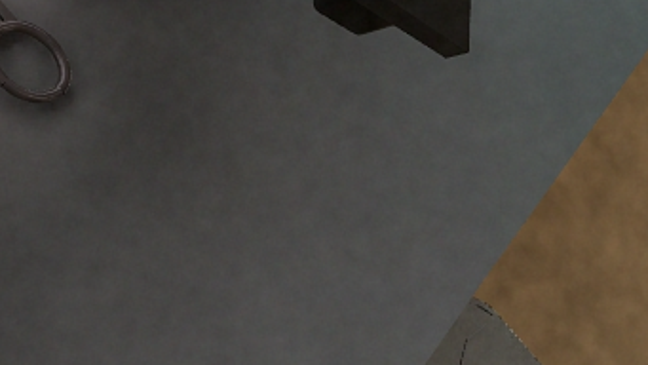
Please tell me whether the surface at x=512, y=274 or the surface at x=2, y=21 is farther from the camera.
The surface at x=512, y=274

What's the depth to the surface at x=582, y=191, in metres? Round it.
1.3m

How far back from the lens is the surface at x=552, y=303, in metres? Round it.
1.3m

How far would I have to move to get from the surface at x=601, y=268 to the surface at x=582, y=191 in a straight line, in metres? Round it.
0.1m

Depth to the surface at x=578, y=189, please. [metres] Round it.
1.3m

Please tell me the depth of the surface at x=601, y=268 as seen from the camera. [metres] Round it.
1.3m

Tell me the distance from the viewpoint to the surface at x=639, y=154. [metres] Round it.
1.4m

